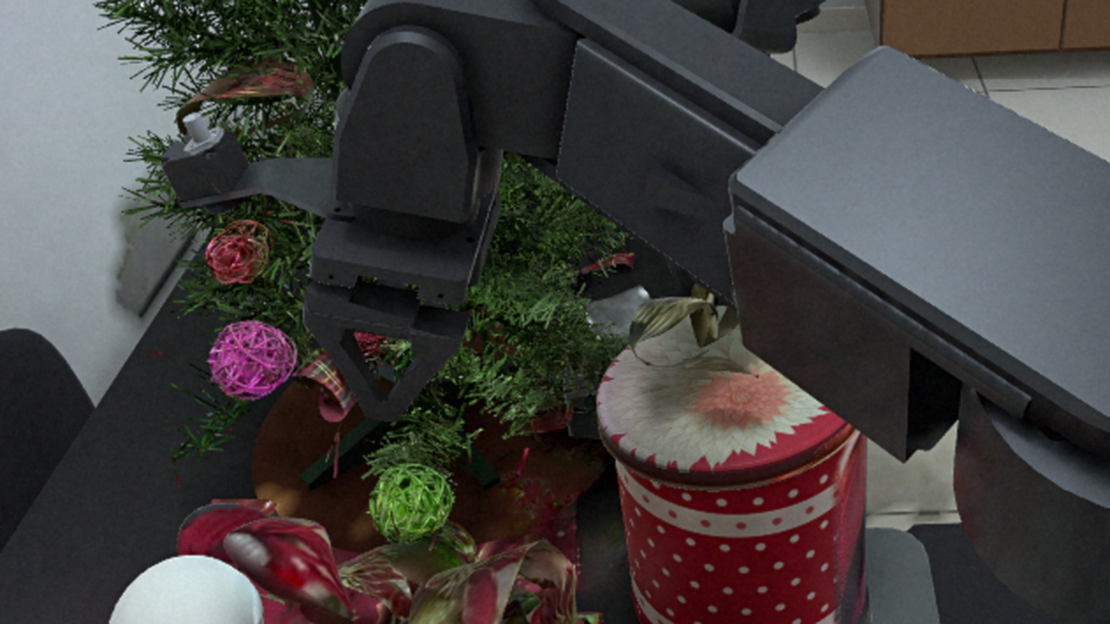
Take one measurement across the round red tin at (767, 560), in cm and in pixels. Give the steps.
Physical size ~ 14.6 cm
Endpoints: (631, 577), (865, 548)
Apparent size = sqrt((865 - 631)**2 + (577 - 548)**2) = 236 px
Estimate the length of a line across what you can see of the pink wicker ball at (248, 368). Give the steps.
Physical size ~ 4.6 cm
Endpoints: (237, 397), (267, 323)
Apparent size = sqrt((267 - 237)**2 + (397 - 323)**2) = 80 px
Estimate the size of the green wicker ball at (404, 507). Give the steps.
Physical size ~ 4.8 cm
Endpoints: (383, 534), (435, 471)
Apparent size = sqrt((435 - 383)**2 + (534 - 471)**2) = 82 px
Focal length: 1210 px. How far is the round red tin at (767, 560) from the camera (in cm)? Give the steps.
Distance from the camera = focal length * physical size / apparent size = 1210 * 14.6 / 236 = 74.9 cm
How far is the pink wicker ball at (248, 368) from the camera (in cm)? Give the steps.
Distance from the camera = focal length * physical size / apparent size = 1210 * 4.6 / 80 = 69.6 cm
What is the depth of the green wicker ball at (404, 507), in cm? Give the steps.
Distance from the camera = focal length * physical size / apparent size = 1210 * 4.8 / 82 = 70.8 cm
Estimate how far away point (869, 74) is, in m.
0.395
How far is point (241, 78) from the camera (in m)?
0.693
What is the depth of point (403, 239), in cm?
51.6
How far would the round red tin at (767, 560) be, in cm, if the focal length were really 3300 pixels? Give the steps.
Distance from the camera = focal length * physical size / apparent size = 3300 * 14.6 / 236 = 204.2 cm
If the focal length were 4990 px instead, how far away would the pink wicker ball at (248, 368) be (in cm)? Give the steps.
Distance from the camera = focal length * physical size / apparent size = 4990 * 4.6 / 80 = 286.9 cm
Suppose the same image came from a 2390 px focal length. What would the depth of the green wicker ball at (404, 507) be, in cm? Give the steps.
Distance from the camera = focal length * physical size / apparent size = 2390 * 4.8 / 82 = 139.9 cm
